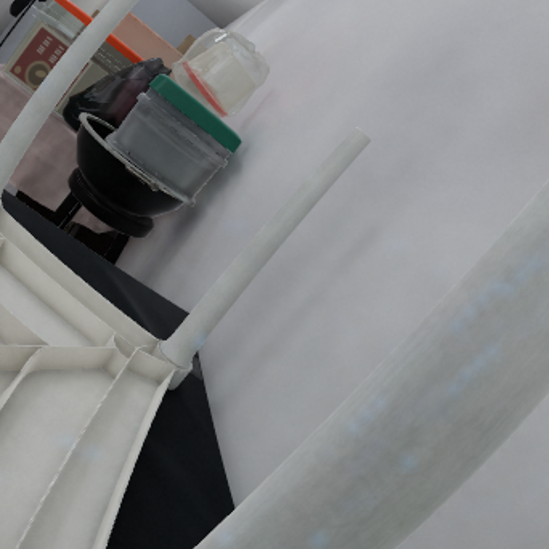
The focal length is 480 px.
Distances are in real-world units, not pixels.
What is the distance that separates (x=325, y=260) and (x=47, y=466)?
0.447 meters

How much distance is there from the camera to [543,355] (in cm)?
7.7

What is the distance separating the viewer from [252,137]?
4.530ft

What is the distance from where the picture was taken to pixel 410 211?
0.577 m

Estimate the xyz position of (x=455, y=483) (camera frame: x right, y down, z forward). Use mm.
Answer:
(35, 42, 83)

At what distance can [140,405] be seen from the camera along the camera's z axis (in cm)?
55.7

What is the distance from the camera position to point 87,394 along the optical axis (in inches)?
19.68

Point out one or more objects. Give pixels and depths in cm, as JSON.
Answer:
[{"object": "clear box", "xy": [178, 156], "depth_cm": 119.4}, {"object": "white table leg", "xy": [371, 475], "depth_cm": 8.4}, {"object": "container lid", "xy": [199, 109], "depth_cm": 115.7}, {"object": "basin", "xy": [92, 151], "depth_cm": 115.0}]

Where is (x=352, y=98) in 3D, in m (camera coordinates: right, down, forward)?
(0.156, -0.375, 0.957)

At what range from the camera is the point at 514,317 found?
78 mm

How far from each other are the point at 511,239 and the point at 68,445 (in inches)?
17.41

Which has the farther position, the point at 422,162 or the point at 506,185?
the point at 422,162

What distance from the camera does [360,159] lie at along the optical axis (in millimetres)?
762

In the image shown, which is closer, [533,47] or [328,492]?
[328,492]

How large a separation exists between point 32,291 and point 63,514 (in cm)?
32.7

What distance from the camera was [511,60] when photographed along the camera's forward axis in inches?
23.26

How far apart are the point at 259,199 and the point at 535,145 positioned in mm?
641

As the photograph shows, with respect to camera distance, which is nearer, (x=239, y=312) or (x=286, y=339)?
(x=286, y=339)
